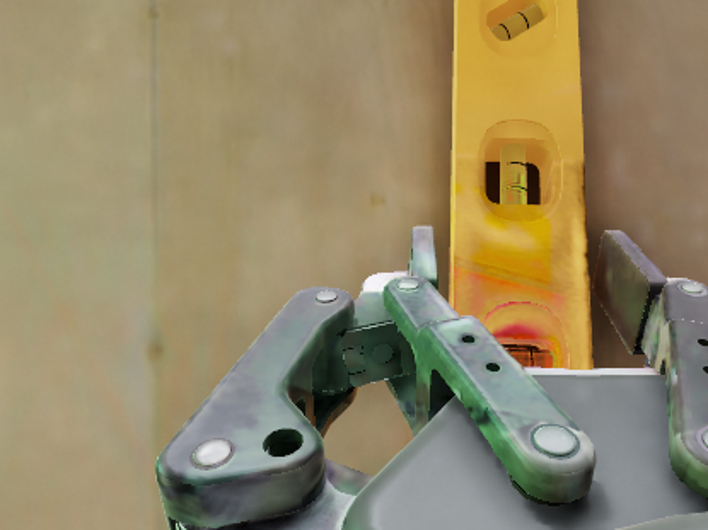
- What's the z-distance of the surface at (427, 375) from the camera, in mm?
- 107 millimetres from the camera.
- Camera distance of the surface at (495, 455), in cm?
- Depth: 8.4 centimetres.
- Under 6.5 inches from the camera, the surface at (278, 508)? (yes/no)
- yes
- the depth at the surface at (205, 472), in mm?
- Its depth is about 82 millimetres.
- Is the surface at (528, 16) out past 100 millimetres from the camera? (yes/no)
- yes
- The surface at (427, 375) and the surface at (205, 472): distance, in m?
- Estimated: 0.043 metres.
